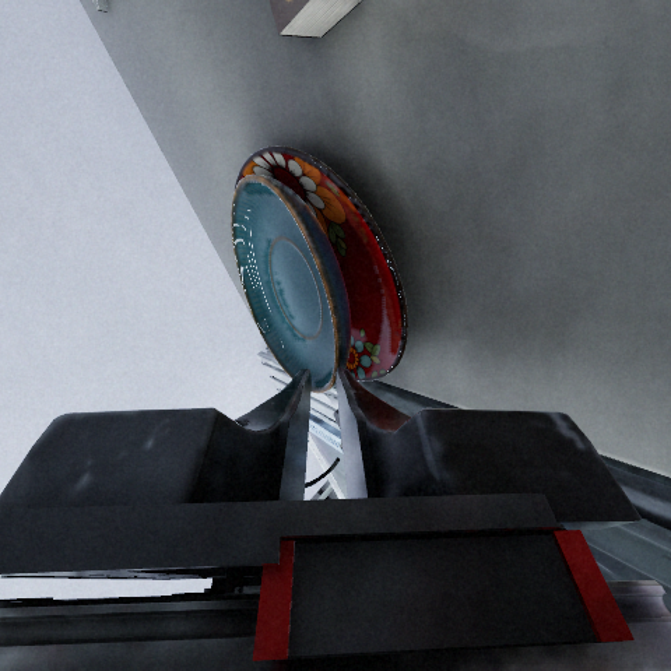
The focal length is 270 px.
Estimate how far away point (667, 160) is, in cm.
7.0
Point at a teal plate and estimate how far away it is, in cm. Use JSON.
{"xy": [301, 313], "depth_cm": 19.2}
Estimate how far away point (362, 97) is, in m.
0.114
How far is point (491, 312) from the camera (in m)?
0.125
